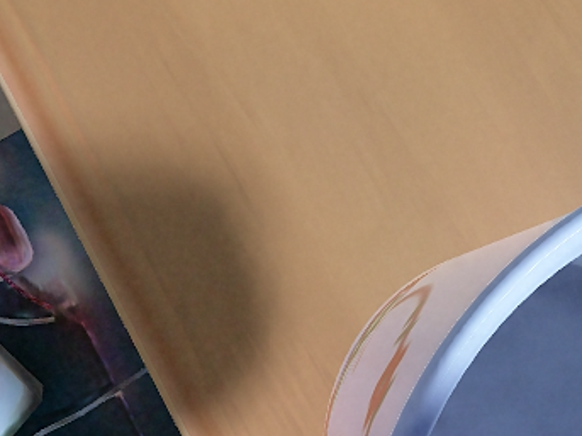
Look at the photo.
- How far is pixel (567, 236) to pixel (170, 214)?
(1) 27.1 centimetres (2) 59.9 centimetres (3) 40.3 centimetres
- 1
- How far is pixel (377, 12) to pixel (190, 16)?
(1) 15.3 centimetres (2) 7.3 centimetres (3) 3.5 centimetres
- 2
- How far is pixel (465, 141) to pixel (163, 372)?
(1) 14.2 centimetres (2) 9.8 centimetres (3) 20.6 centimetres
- 1
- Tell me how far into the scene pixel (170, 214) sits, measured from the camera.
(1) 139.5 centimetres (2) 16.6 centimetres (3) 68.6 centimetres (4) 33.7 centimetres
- 4
